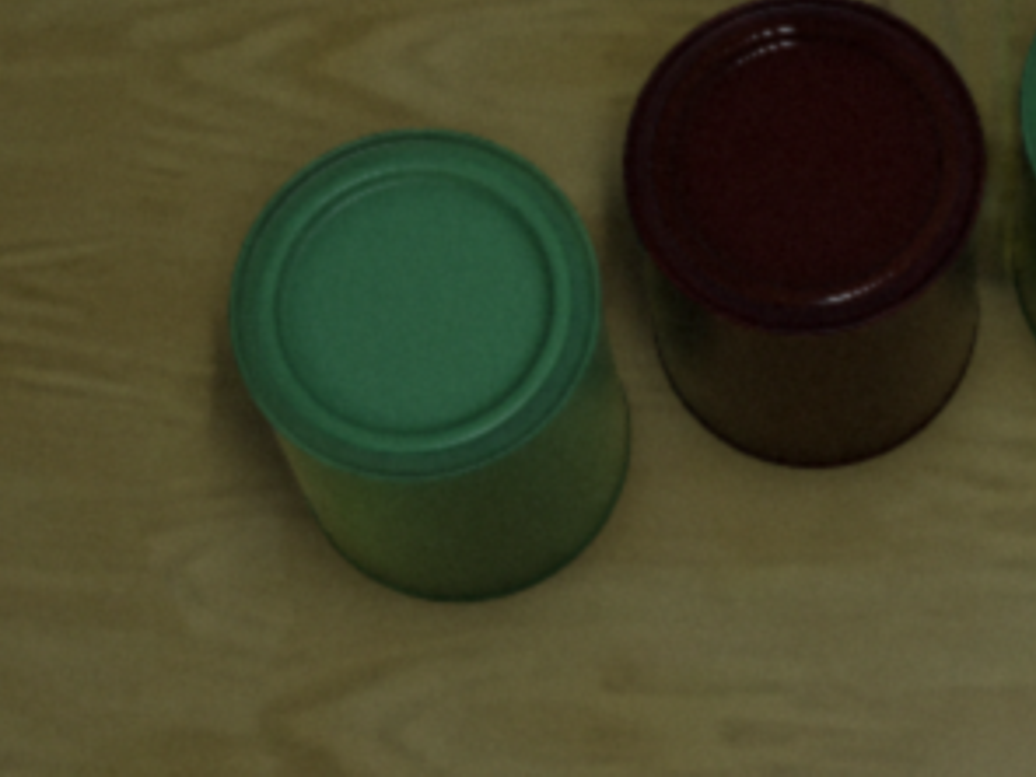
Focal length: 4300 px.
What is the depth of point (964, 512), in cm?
132.4
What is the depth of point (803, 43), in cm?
123.0
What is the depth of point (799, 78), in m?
1.226
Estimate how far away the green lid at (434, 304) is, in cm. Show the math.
Physical size ≈ 8.8 cm
Edge pixels: (255, 304), (574, 304)
Apparent size = 574 − 255 = 319 px
Distance = focal length × physical size / apparent size = 4300 × 8.8 / 319 = 118.6 cm
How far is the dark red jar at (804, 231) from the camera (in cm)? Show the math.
Physical size ≈ 9.6 cm
Edge pixels: (637, 231), (980, 231)
Apparent size = 980 − 637 = 343 px
Distance = focal length × physical size / apparent size = 4300 × 9.6 / 343 = 120.3 cm
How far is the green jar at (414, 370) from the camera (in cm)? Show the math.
Physical size ≈ 9.9 cm
Edge pixels: (255, 404), (608, 329)
Apparent size = √((608 − 255)² + (404 − 329)²) = 361 px
Distance = focal length × physical size / apparent size = 4300 × 9.9 / 361 = 117.9 cm
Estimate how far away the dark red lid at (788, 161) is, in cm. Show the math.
Physical size ≈ 8.7 cm
Edge pixels: (651, 161), (961, 161)
Apparent size = 961 − 651 = 310 px
Distance = focal length × physical size / apparent size = 4300 × 8.7 / 310 = 120.7 cm
